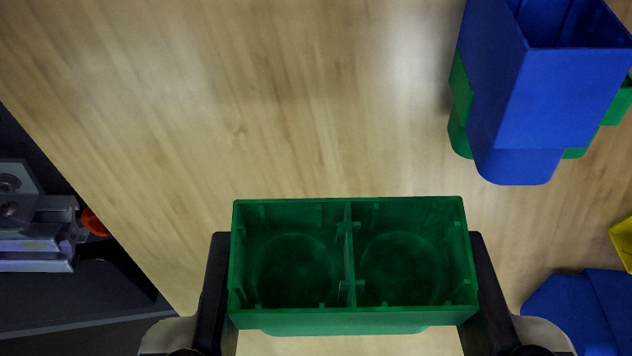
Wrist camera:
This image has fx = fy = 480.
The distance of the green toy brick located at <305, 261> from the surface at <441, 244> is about 4.5 centimetres.
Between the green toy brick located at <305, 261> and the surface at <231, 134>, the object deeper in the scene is the surface at <231, 134>.
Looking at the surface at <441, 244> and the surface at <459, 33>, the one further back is the surface at <459, 33>.
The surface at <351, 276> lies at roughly 12.1 centimetres from the camera.
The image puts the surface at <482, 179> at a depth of 26.3 centimetres.
